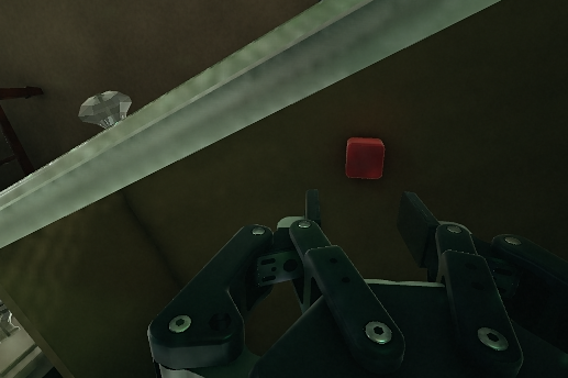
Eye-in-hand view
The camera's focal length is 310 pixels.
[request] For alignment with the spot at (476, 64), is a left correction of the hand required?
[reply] No
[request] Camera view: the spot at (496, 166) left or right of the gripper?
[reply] I'm going with right.
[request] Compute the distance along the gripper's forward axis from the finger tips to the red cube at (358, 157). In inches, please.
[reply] 2.2 in forward.
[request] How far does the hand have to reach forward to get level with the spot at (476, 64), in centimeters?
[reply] Still 7.5 cm.
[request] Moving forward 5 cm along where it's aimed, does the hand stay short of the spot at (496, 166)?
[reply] Yes
